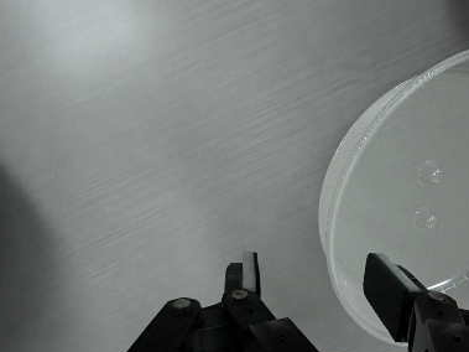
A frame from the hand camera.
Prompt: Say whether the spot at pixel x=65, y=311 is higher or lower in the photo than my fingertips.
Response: lower

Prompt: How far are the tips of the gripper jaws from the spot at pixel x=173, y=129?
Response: 16.1 cm

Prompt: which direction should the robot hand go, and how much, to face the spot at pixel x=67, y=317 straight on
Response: 18.0 cm to the left, 10.0 cm down

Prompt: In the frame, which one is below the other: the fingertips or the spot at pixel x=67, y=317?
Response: the spot at pixel x=67, y=317

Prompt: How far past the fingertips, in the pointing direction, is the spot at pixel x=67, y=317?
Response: 11.4 cm

